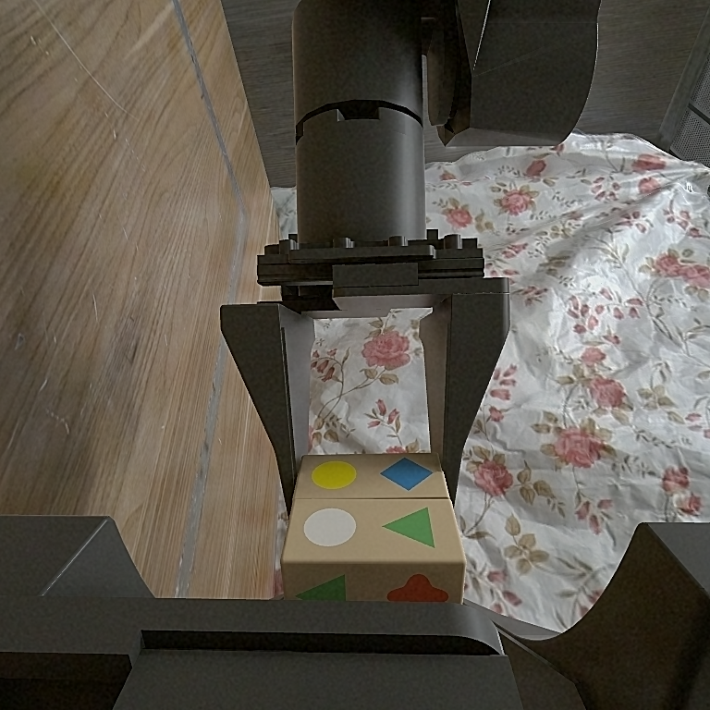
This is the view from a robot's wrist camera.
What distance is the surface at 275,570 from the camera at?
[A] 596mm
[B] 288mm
[A]

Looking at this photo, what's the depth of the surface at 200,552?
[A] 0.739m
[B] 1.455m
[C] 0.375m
[C]

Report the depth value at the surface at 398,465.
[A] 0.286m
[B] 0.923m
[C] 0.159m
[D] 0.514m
[C]

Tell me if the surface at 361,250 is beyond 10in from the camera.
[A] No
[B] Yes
[A]

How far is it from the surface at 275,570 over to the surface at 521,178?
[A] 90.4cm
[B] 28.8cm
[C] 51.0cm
[A]

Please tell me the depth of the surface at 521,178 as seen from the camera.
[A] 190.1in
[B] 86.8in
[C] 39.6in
[C]

